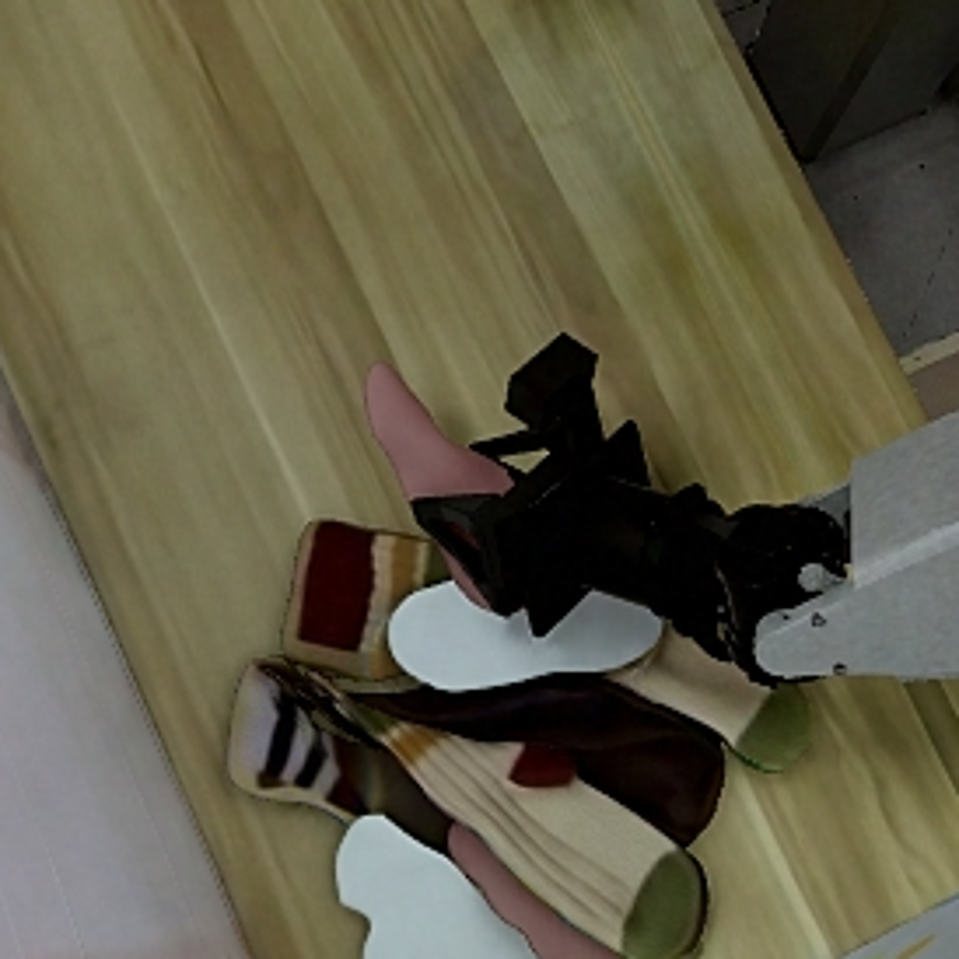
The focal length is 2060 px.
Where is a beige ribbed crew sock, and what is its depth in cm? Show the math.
Position in the image: (519, 796)
Endpoints: (478, 836), (552, 746)
Span in pixels = sqrt((552 - 478)^2 + (836 - 746)^2) = 117 px
Real span ≈ 6.9 cm
Distance from the camera = focal length * real span / span in pixels = 2060 * 6.9 / 117 = 121.5 cm
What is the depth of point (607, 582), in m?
1.008
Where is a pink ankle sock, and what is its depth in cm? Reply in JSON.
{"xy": [390, 404], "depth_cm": 109.2}
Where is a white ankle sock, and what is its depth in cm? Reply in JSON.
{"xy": [414, 946], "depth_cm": 115.5}
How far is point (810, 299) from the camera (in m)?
1.259
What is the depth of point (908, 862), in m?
1.183
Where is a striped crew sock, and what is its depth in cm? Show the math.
Position in the image: (369, 582)
Endpoints: (353, 678), (382, 529)
Span in pixels = sqrt((382 - 353)^2 + (678 - 529)^2) = 152 px
Real span ≈ 8.8 cm
Distance from the camera = focal length * real span / span in pixels = 2060 * 8.8 / 152 = 119.3 cm
